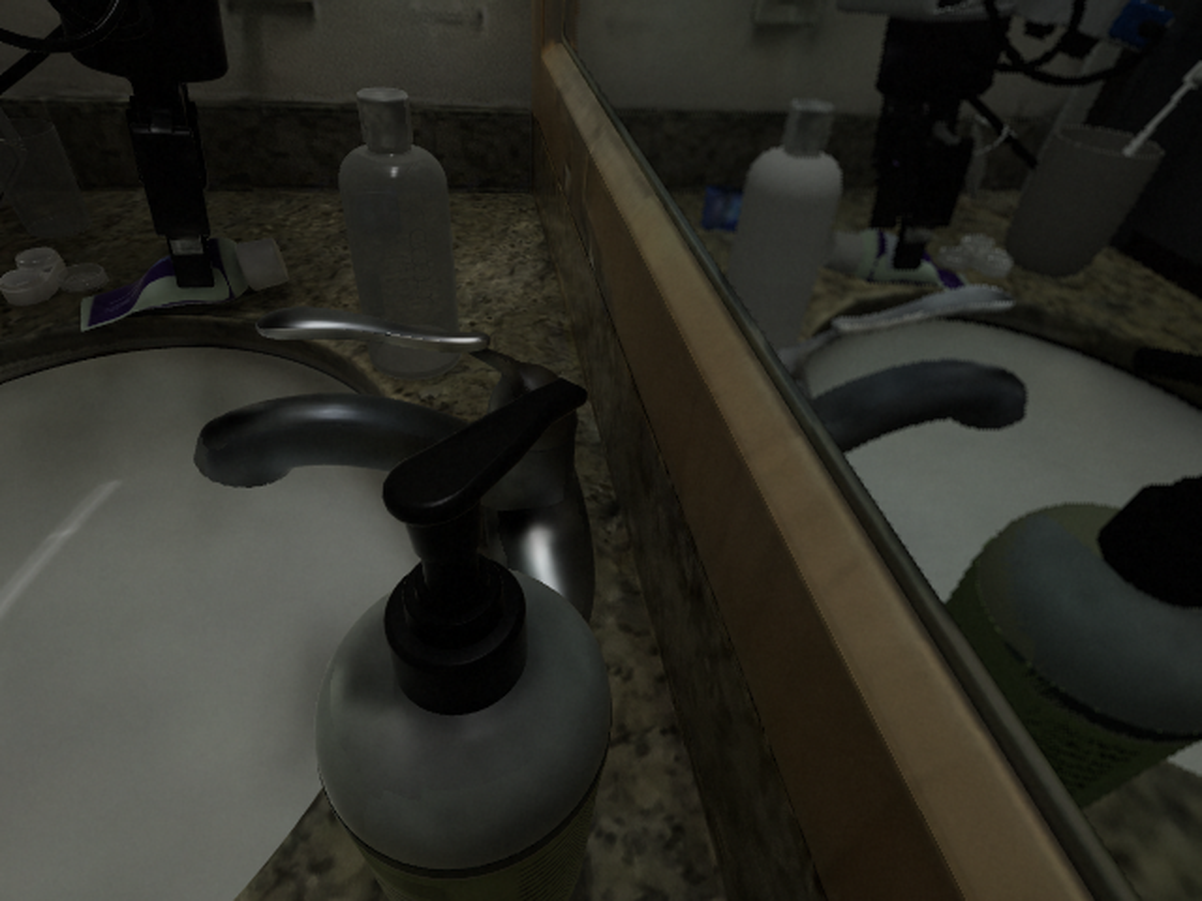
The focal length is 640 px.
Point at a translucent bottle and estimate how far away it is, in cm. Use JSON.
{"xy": [400, 181], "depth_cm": 33.5}
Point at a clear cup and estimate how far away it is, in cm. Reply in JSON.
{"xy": [32, 164], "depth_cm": 47.9}
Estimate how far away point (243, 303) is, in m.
0.466
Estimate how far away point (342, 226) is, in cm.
57.1
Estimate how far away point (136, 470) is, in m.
0.480
